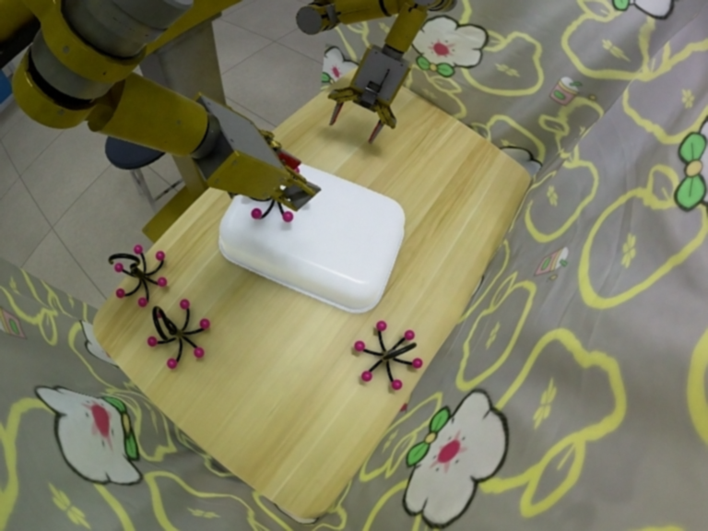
distance from camera to the stool at (131, 161)? No need to be exact. Answer: 1.01 meters
the depth at pixel (291, 130)? No need to be exact. Answer: 0.80 meters
1 meter: is pixel (379, 233) farther than that from the camera? (Y/N) Answer: N
Find the depth of the black hook at (137, 272). No need to be exact. Answer: 0.57 meters
How far does the stool at (131, 161) sit from the black hook at (137, 272)? No need to be exact. Answer: 0.70 meters
camera to pixel (451, 240) distance pls
No need to be exact. Answer: 0.75 meters
How far from the camera would you say pixel (403, 151) is? No need to be exact. Answer: 0.82 meters
